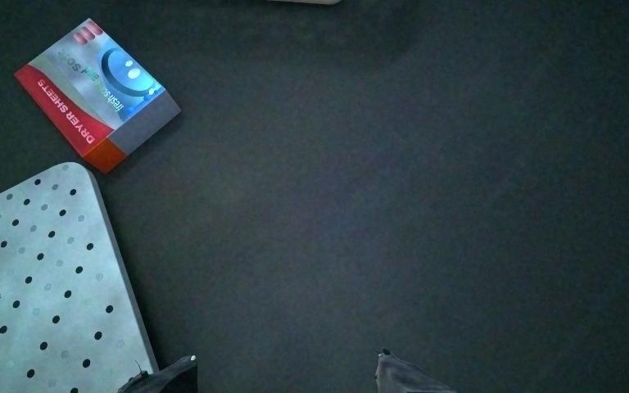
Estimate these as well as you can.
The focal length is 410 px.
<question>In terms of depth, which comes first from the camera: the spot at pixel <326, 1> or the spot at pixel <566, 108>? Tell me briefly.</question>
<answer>That's the spot at pixel <566, 108>.</answer>
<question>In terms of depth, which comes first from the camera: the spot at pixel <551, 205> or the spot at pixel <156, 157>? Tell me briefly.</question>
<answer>That's the spot at pixel <551, 205>.</answer>
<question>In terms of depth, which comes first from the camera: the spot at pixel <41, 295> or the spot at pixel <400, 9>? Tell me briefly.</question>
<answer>That's the spot at pixel <41, 295>.</answer>
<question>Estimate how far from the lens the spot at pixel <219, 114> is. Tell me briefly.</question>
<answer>Estimated at 0.336 metres.</answer>
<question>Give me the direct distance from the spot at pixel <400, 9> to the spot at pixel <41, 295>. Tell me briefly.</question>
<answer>Around 0.345 metres.</answer>
